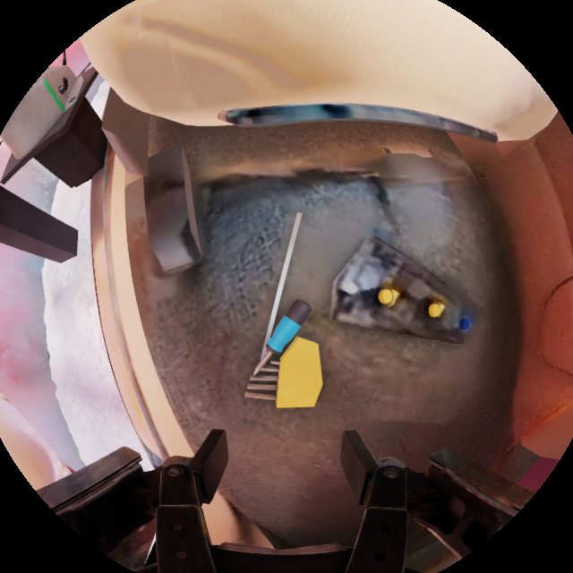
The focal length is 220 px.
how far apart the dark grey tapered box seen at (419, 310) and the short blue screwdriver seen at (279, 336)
15.6 cm
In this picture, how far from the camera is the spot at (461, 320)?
21.2 cm
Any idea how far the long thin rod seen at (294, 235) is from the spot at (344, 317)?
10.1 cm
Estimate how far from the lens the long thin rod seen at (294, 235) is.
23.5 cm
